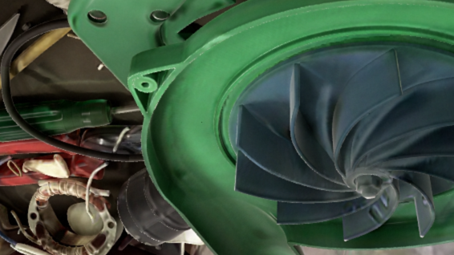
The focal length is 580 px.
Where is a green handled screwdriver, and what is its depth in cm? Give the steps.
Location: (65, 123)
Opposite edges: (76, 101), (78, 128)
Apparent size = √((78 - 76)² + (128 - 101)²) = 27 px
Real size ≈ 2.1 cm
Depth = focal length · real size / apparent size = 580 · 2.1 / 27 = 45.1 cm
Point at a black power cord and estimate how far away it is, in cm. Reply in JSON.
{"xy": [29, 36], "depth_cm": 36.8}
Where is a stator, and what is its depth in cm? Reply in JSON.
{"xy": [99, 225], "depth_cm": 50.7}
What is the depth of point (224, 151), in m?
0.265
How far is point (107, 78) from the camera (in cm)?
41.8
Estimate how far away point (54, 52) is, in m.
0.399
